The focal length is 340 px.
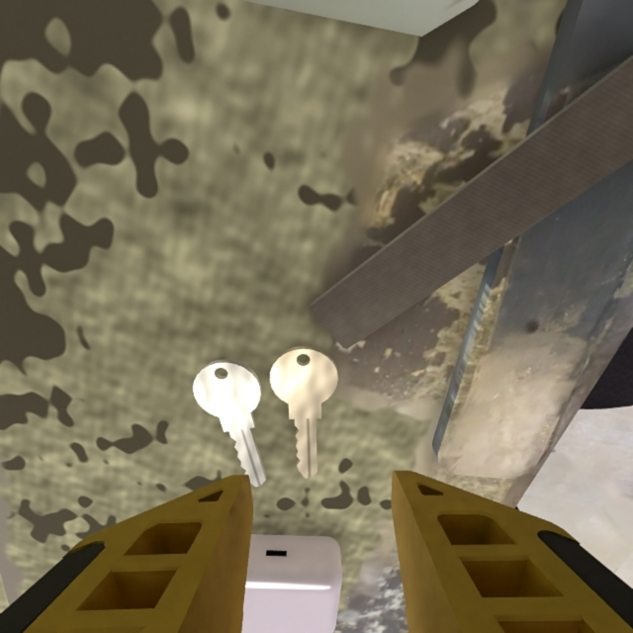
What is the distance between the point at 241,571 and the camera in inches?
3.04

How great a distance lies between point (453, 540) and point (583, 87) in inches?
4.43

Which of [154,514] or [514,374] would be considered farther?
[514,374]

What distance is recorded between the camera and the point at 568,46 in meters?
0.083

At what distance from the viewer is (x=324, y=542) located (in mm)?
154

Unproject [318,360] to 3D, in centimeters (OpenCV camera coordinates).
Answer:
(0.1, 1.6, 12.1)

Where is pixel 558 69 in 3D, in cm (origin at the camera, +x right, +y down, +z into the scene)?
(6.1, -6.3, 8.6)

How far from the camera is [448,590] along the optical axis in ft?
0.154

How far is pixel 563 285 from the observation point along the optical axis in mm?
107

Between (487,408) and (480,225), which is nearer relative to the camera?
(480,225)

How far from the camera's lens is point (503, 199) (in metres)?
0.093

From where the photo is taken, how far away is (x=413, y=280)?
105 mm

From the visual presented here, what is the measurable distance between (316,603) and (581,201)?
7.05 inches

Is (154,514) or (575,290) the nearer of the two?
(154,514)

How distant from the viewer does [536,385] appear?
4.76 inches

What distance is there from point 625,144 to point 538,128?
0.069ft
